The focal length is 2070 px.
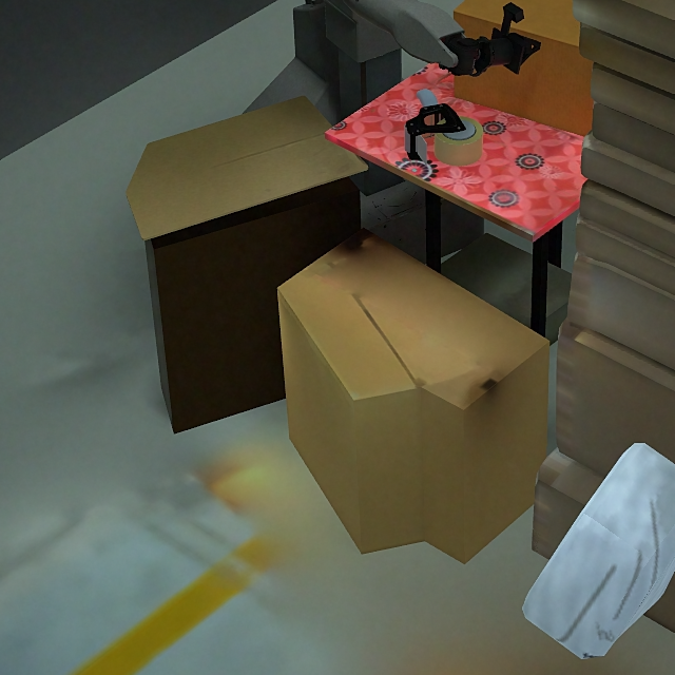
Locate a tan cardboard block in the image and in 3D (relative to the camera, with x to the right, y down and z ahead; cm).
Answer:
(382,387), at (9.6, 10.7, 442.9)

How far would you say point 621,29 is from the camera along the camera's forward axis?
3857 millimetres

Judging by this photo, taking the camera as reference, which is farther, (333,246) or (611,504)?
(333,246)

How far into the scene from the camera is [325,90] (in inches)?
210.68

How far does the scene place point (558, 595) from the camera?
12.694 ft

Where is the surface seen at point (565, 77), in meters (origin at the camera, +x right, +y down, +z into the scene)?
(0.504, -0.573, 4.558)

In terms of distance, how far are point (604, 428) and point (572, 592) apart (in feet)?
2.099

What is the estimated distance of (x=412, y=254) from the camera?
5385 mm

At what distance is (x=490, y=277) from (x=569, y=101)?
2.666 feet

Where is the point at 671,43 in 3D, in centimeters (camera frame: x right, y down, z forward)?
(61.3, -53.9, 379.3)

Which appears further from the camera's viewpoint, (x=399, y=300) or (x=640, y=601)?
(x=399, y=300)

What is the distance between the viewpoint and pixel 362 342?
4.550m

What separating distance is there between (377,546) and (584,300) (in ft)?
2.648

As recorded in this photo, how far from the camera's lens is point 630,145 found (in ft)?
13.275

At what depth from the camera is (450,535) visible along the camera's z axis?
463.7 centimetres

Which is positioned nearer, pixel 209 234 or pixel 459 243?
pixel 209 234

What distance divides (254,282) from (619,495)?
4.395 feet

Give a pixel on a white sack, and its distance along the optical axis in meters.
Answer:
(624, 521), 3.798 meters

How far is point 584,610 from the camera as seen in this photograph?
3852 mm
